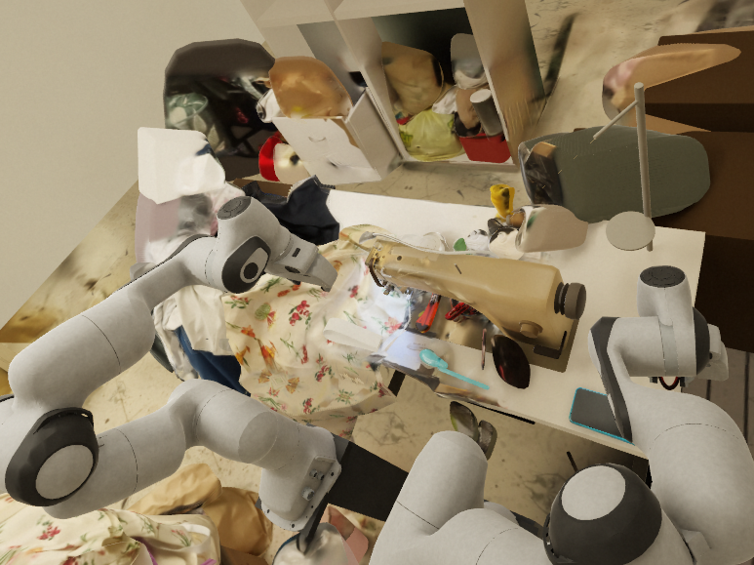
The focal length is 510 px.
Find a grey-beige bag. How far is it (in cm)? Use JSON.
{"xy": [546, 227], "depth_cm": 128.0}
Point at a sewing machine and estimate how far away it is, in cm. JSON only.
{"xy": [491, 290], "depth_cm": 108.9}
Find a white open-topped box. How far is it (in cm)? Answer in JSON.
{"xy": [335, 140], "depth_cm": 258.0}
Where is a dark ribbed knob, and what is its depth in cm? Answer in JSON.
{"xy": [569, 303], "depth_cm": 101.9}
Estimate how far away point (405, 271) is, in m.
1.204
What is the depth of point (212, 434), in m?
0.927
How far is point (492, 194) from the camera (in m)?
1.404
